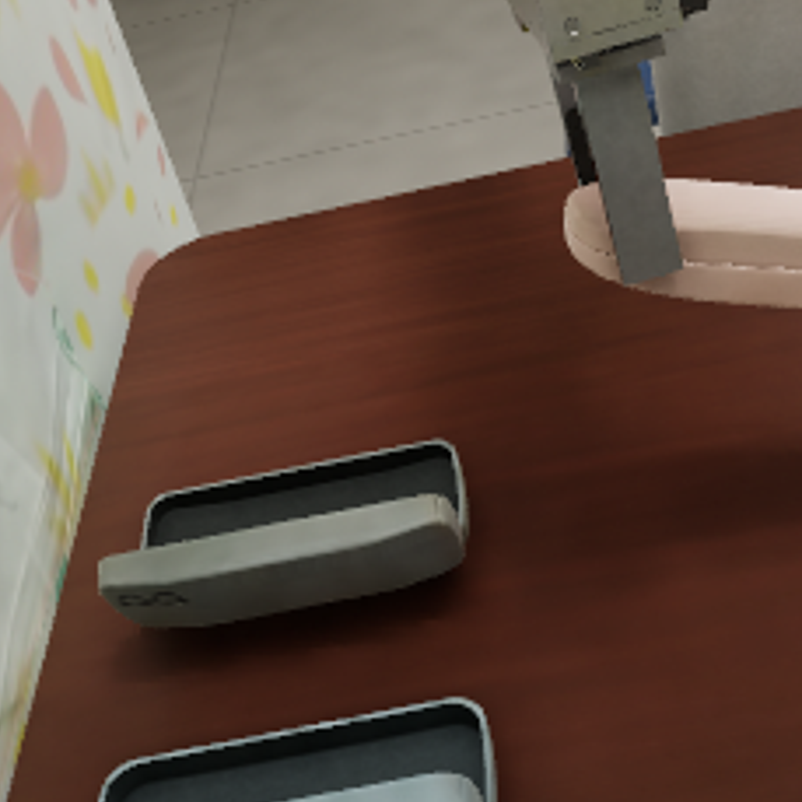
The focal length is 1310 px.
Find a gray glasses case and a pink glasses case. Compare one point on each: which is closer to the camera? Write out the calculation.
Gray glasses case: pixel (365, 499), depth ≈ 66.1 cm
Pink glasses case: pixel (796, 246), depth ≈ 50.6 cm
Depths: 50.6 < 66.1
Closer: pink glasses case
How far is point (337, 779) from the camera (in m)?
0.539
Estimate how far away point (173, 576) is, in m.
0.568
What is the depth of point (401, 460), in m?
0.664
